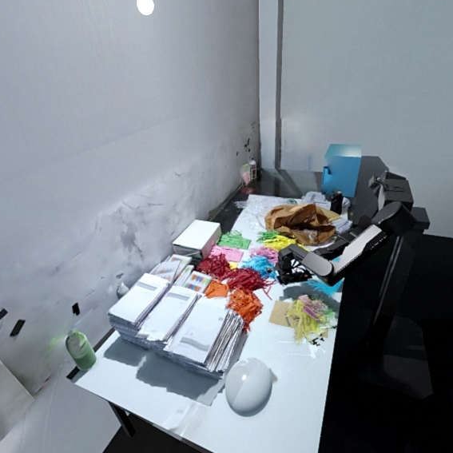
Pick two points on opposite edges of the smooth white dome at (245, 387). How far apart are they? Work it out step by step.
Actual size ~ 19.4 cm
Edge pixels: (225, 387), (272, 387)
Size in pixels = 272 - 225 = 47 px
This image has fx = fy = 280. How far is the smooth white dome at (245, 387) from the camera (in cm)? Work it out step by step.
Depth = focal length * actual size / size in pixels = 280 * 19.4 / 47 = 115.6 cm
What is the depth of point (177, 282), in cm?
176.4
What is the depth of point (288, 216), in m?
2.075
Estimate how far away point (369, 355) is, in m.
1.815
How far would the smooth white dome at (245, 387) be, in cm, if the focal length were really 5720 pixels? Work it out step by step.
Depth = focal length * actual size / size in pixels = 5720 * 19.4 / 47 = 2361.0 cm
